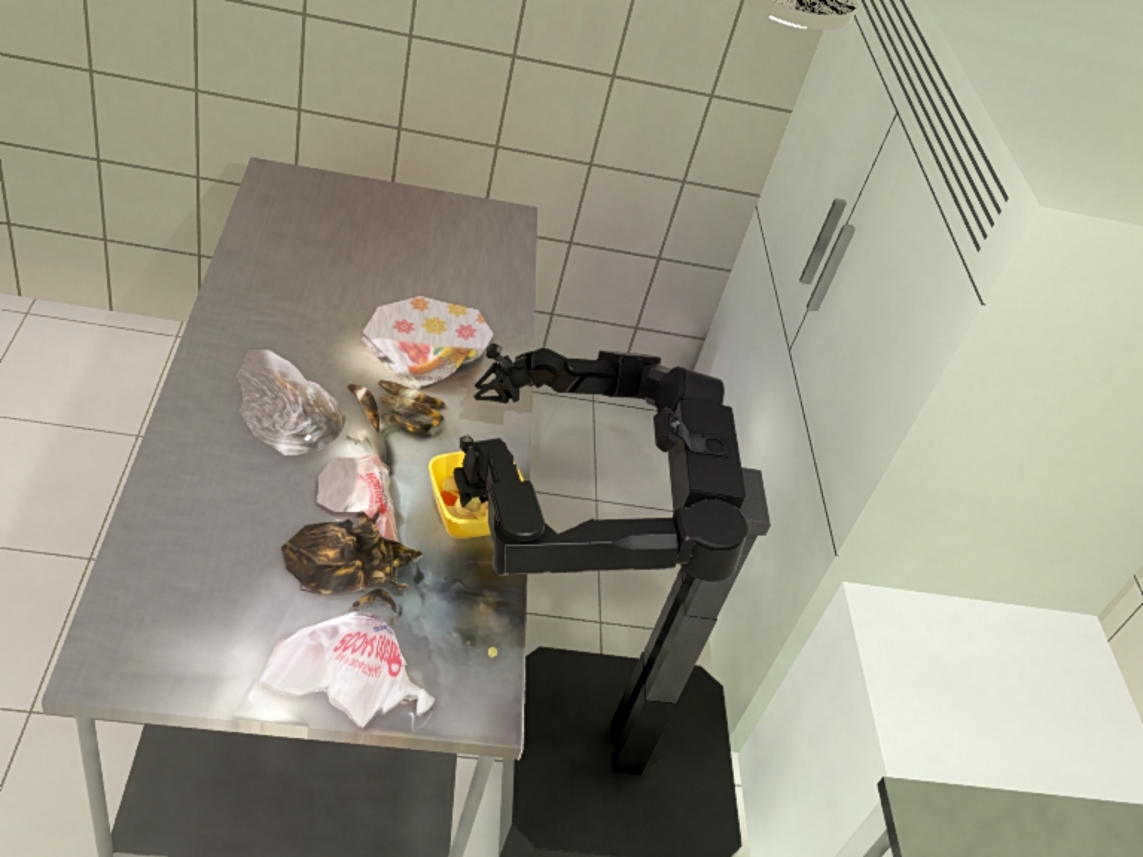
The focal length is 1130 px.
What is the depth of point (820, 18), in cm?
104.0
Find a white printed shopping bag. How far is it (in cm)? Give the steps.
Position in the image: (363, 640)
Opposite edges: (284, 638), (426, 692)
Size in pixels = √((426 − 284)² + (692 − 638)²) = 152 px
Real size ≈ 30.2 cm
Distance from the camera = focal length × real size ÷ size in pixels = 1130 × 30.2 ÷ 152 = 224.5 cm
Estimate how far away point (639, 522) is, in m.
2.112
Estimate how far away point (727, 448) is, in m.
2.250
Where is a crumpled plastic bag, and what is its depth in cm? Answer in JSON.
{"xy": [282, 390], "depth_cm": 267.6}
